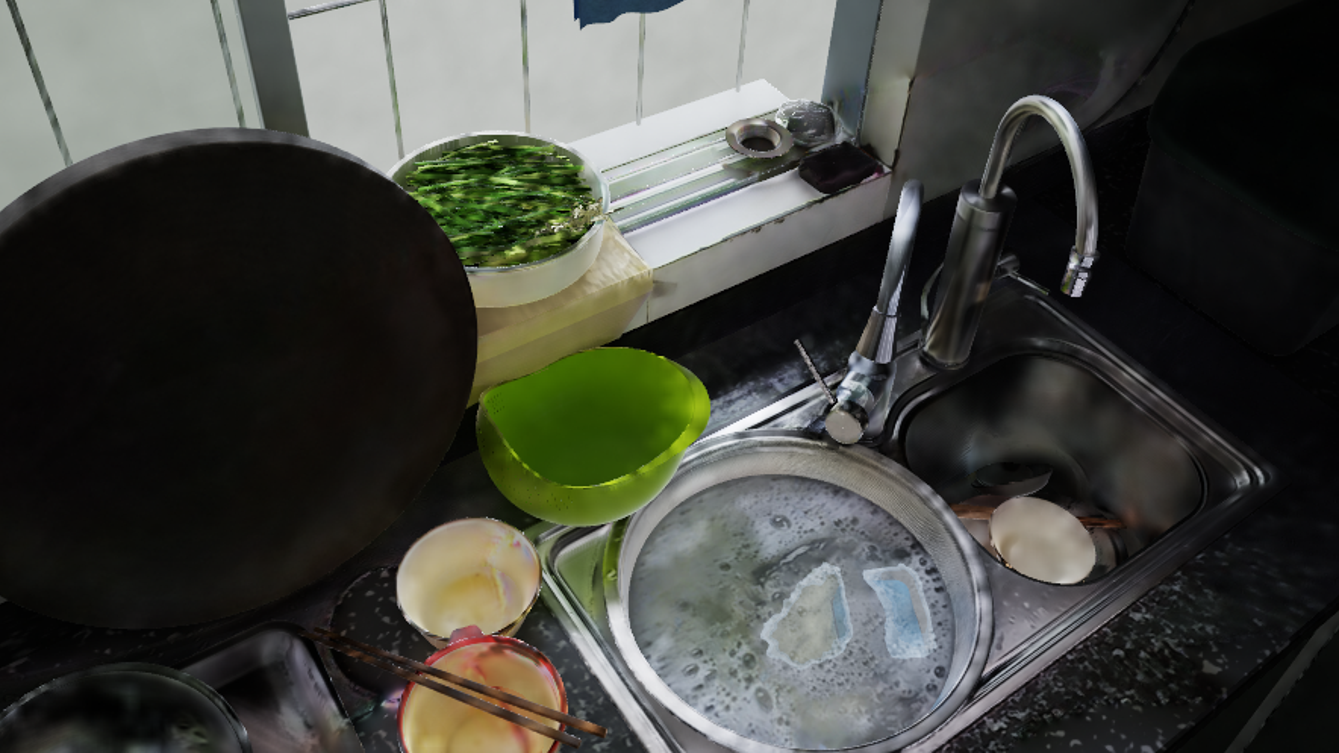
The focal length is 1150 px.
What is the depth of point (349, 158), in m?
0.874
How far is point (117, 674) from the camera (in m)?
0.832
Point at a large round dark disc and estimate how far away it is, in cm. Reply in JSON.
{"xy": [114, 367], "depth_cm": 82.6}
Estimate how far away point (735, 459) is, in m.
1.167
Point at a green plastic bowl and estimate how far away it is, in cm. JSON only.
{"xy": [639, 409], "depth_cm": 115.2}
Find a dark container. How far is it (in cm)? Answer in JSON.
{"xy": [1303, 84], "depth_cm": 118.7}
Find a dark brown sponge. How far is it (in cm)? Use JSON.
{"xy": [827, 176], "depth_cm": 124.5}
